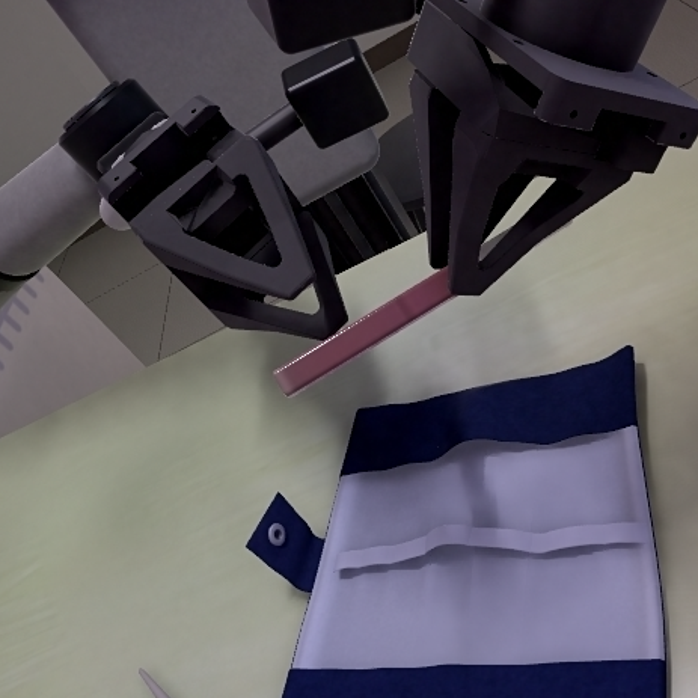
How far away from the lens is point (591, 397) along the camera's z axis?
1.456ft

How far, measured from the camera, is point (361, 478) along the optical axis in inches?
19.69

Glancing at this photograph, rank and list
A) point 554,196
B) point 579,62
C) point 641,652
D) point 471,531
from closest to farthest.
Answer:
point 579,62
point 554,196
point 641,652
point 471,531

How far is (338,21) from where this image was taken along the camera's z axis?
0.22 metres

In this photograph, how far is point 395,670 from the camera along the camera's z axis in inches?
15.61

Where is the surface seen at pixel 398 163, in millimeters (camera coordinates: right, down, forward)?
(89, -331, 1408)

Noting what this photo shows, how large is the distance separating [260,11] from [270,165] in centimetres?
12.4

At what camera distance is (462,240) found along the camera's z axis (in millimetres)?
289

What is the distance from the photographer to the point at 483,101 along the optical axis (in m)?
0.25

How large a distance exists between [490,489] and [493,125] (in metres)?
0.25

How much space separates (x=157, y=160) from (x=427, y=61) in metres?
0.14

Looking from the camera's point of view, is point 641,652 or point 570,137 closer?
point 570,137

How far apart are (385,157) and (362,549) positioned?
109.5 cm

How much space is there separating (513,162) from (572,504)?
0.725 feet

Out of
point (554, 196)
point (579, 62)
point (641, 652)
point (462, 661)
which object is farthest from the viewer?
point (462, 661)

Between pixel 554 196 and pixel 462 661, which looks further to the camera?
pixel 462 661

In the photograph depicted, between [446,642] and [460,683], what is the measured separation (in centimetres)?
2.4

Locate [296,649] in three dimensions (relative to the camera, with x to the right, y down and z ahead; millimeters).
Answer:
(-28, 159, 433)

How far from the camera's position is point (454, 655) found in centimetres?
38.8

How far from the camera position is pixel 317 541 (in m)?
0.48

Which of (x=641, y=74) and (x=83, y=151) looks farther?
(x=83, y=151)

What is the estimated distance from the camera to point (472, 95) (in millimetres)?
256

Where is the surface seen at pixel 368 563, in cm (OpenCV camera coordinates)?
(1.1, 11.7, 44.4)
